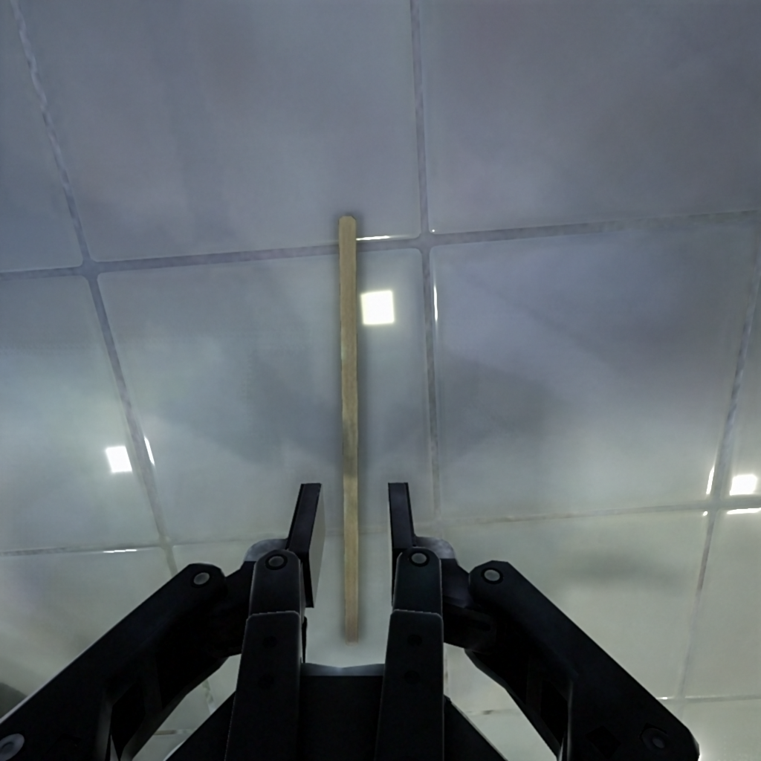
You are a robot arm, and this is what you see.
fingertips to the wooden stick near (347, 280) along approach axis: 0.7 in
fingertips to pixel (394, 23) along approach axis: 0.8 in
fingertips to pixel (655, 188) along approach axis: 0.8 in
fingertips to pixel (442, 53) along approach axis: 0.8 in
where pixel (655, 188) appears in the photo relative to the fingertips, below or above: above
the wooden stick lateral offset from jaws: left by 0.1 in
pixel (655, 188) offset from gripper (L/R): right by 3.7 in
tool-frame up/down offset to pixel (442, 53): up by 5.6 in
